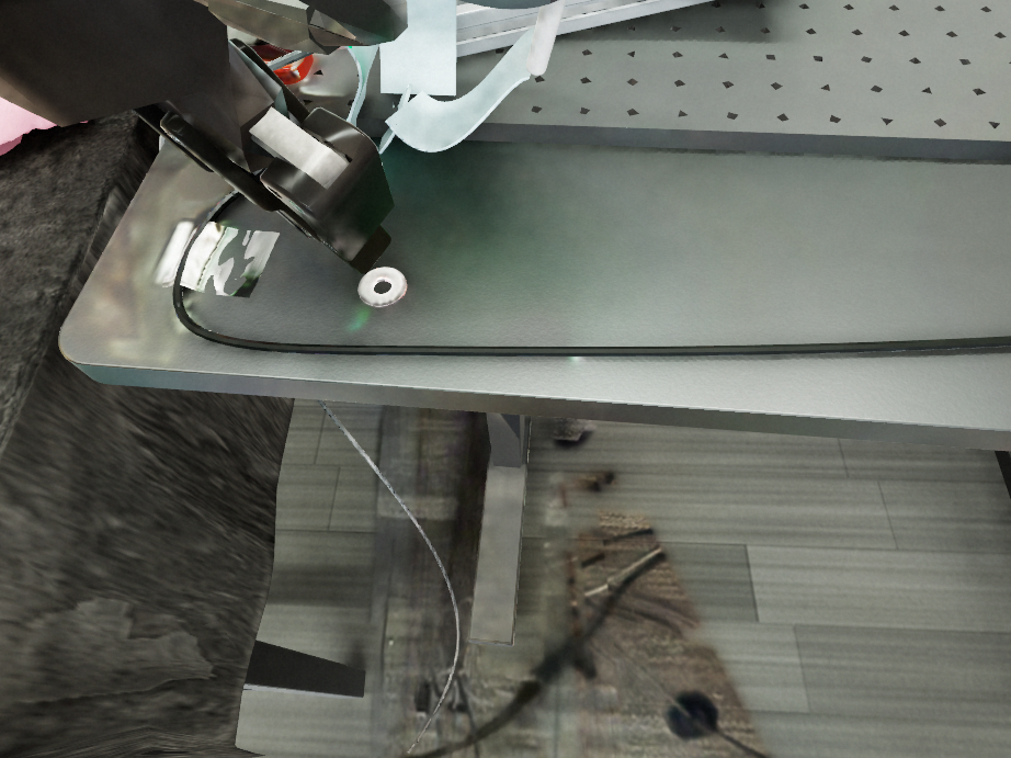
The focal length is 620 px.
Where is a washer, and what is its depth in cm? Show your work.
Position in the image: (368, 300)
Opposite edges: (359, 295), (405, 279)
Apparent span = √((405 − 359)² + (295 − 279)²) = 49 px
Actual span ≈ 2.2 cm
Depth = focal length × actual span ÷ apparent span = 620 × 2.2 ÷ 49 = 27.8 cm
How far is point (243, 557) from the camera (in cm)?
48.7
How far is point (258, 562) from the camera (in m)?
0.510
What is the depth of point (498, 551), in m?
1.010
